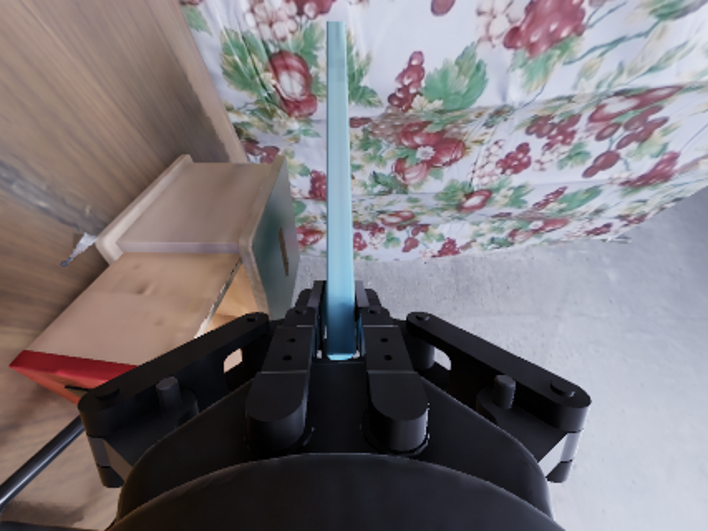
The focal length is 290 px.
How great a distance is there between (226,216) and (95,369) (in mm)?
129

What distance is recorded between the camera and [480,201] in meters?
0.620

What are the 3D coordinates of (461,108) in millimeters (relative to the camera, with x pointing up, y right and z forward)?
(217, 148, 407)

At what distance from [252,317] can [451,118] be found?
0.453 meters

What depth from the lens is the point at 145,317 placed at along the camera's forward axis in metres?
0.170

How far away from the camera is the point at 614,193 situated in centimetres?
61.0

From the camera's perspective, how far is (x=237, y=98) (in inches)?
15.75

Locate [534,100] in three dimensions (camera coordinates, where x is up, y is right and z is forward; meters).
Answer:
(0.220, 0.240, 0.397)

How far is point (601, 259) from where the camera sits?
0.931 metres

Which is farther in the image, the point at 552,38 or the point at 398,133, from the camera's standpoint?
the point at 398,133

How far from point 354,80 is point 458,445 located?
41.4 cm

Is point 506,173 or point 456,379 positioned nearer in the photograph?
point 456,379

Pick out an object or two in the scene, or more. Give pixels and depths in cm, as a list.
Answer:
- wooden box (262,219): 22.2 cm
- coloured craft card pack (340,296): 13.0 cm

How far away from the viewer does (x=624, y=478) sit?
71.0cm

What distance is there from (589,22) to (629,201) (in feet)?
1.528

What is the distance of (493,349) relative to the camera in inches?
3.71

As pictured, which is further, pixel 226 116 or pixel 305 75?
pixel 226 116

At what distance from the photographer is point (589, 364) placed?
809mm
